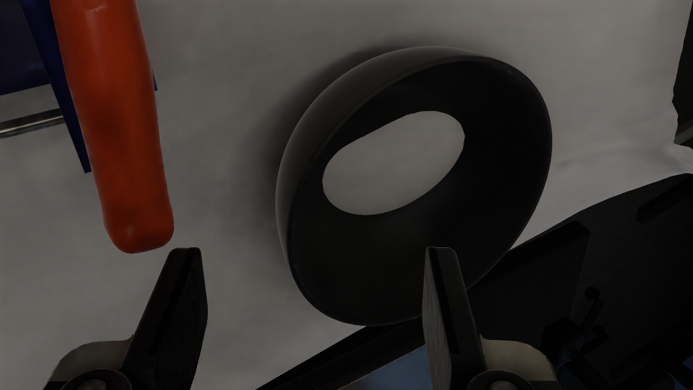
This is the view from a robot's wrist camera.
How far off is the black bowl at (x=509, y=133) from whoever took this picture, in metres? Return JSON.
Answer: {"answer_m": 0.373}
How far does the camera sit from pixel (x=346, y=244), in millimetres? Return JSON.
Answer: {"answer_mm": 390}
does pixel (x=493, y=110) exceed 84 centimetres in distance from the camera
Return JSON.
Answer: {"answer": false}
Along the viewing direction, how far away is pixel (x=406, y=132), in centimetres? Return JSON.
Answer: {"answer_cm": 37.7}
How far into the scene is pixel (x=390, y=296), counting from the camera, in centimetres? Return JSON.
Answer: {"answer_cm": 38.3}
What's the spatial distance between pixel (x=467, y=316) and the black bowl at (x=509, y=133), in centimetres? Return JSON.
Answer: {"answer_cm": 27.8}
